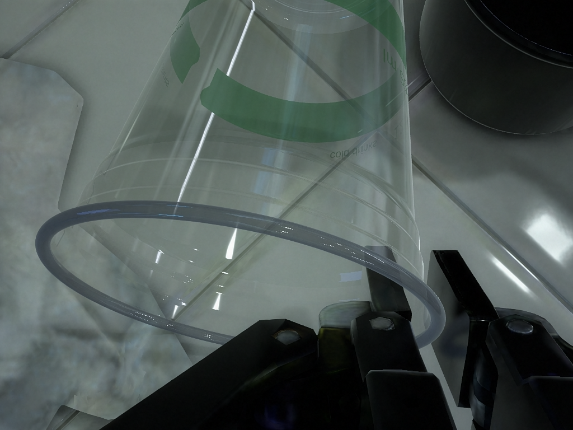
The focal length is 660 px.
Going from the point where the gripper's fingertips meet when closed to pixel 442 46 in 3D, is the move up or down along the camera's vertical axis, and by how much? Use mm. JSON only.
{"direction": "up", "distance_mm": 70}

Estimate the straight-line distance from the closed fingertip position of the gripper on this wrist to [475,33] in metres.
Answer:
0.07

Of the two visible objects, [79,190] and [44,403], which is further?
[79,190]

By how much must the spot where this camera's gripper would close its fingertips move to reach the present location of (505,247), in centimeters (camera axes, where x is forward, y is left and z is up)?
(4.8, -4.2, 0.7)

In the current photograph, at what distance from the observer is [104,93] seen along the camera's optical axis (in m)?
0.23

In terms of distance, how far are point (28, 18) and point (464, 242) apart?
0.570 feet

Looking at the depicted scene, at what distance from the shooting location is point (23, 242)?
8.51 inches

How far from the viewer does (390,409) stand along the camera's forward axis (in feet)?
0.31

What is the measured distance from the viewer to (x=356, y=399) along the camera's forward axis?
126mm

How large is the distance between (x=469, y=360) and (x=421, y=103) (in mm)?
116

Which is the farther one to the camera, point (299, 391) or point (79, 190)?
point (79, 190)

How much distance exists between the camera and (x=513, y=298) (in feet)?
0.70

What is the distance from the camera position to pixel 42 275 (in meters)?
0.21

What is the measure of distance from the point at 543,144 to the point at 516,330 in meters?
0.12

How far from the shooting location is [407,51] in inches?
9.21

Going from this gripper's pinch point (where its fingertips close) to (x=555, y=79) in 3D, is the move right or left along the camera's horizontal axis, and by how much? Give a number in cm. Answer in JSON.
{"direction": "right", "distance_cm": 4.1}

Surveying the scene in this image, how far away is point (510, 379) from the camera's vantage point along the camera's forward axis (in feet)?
0.37

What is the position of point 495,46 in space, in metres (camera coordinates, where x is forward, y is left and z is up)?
(0.176, -0.056, 0.045)

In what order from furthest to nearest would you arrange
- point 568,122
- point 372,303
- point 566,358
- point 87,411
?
point 568,122
point 87,411
point 372,303
point 566,358

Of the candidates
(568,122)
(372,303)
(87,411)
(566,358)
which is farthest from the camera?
(568,122)

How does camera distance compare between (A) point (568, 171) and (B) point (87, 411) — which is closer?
(B) point (87, 411)

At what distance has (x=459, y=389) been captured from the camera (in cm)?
14.0

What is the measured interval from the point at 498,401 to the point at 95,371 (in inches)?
5.01

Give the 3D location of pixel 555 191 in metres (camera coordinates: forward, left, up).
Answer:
(0.221, -0.090, 0.008)

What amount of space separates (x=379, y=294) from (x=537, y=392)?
0.05 metres

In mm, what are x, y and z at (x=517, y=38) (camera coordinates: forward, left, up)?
(167, -59, 45)
